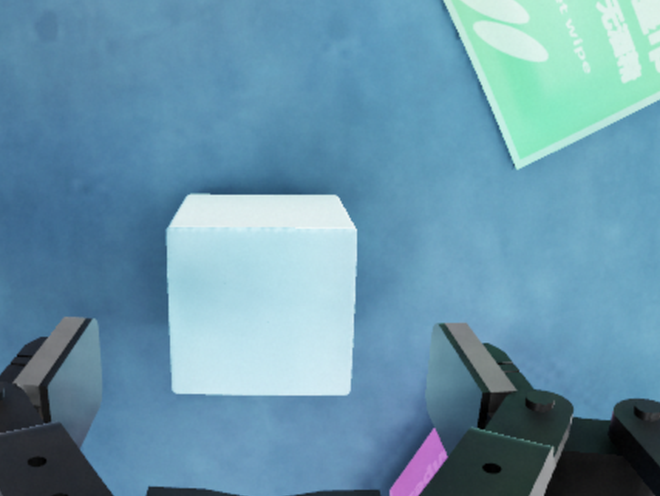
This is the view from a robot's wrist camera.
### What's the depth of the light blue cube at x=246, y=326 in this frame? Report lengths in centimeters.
18.3

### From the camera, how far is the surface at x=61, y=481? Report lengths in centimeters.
7.4

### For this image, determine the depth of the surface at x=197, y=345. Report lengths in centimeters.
18.3

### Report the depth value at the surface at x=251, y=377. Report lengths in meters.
0.187

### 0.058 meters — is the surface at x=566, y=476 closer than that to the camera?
No.

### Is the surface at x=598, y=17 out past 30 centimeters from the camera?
No.

